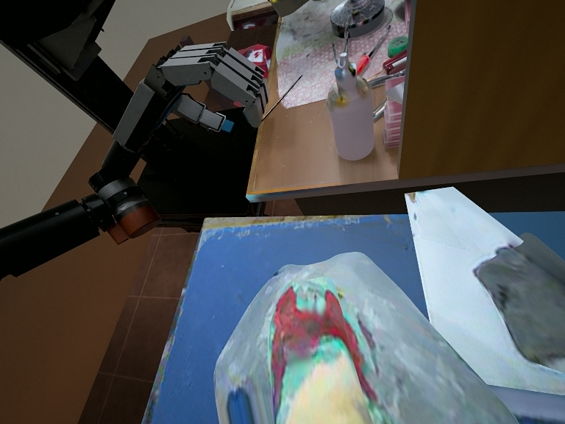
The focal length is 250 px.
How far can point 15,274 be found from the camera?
1.274 ft

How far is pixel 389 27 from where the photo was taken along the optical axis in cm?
42.8

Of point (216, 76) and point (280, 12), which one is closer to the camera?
point (216, 76)

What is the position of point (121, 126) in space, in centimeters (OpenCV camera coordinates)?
(-22.7, -12.0, 35.9)

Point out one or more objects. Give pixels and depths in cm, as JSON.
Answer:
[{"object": "plastic liquid bottle", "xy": [349, 128], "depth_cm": 28.1}]

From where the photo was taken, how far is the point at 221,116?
474 mm

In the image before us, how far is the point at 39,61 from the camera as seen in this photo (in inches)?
25.66

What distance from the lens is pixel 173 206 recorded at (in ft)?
3.114

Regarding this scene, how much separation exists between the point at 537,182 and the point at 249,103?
0.350 metres

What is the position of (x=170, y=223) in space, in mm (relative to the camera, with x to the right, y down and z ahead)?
(-462, 47, 1048)

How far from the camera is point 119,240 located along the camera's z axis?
47.4 cm

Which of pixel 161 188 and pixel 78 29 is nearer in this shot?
pixel 78 29

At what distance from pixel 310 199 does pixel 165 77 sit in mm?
243

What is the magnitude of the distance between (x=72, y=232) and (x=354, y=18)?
59.2 centimetres

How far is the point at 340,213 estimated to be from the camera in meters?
0.398

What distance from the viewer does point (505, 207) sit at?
34.3 cm

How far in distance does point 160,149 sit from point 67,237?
69.1 cm

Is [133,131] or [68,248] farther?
[68,248]
